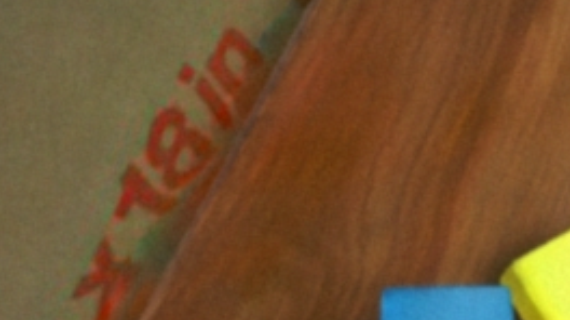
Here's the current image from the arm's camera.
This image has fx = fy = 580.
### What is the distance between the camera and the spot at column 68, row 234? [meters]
I'd estimate 0.206 m.

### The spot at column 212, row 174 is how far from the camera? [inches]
The spot at column 212, row 174 sits about 9.9 in away.

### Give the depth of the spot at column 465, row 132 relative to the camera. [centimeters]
Estimated at 21.0 cm.

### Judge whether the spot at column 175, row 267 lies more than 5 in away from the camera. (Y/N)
Y.

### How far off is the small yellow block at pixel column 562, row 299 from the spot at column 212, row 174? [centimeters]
Roughly 14.9 cm.

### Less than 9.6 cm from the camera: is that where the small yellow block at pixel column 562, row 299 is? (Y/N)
N.

